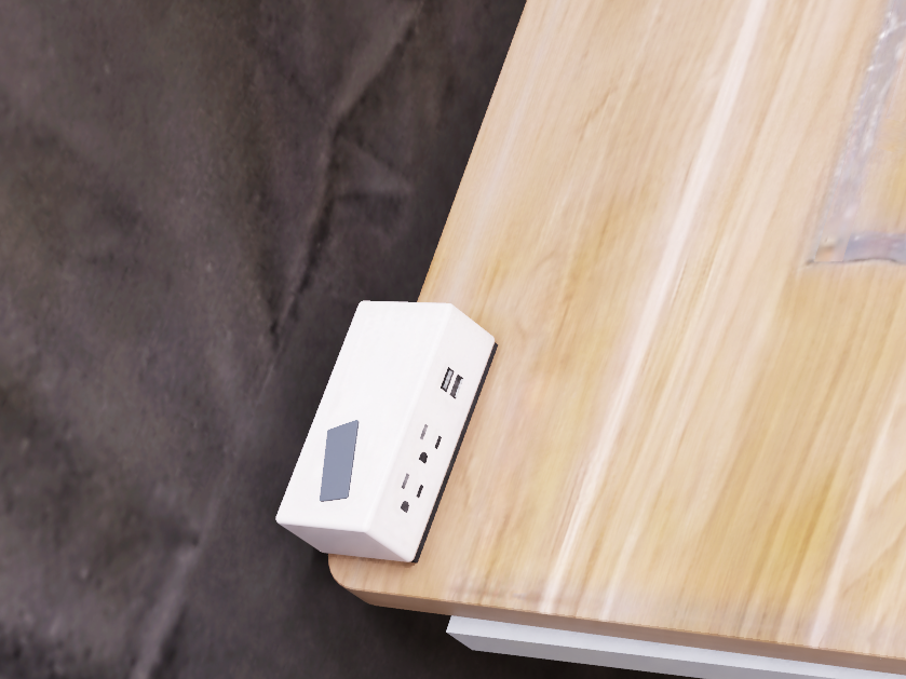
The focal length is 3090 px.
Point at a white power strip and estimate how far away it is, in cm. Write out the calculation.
Pixel: (359, 493)
Opposite edges: (341, 554), (434, 303)
Size in pixels = √((434 - 341)² + (554 - 303)²) = 268 px
Physical size ≈ 14.7 cm
Depth = focal length · physical size / size in pixels = 3090 · 14.7 / 268 = 169.5 cm
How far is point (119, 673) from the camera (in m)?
1.687
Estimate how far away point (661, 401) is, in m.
1.630
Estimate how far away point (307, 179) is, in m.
1.760
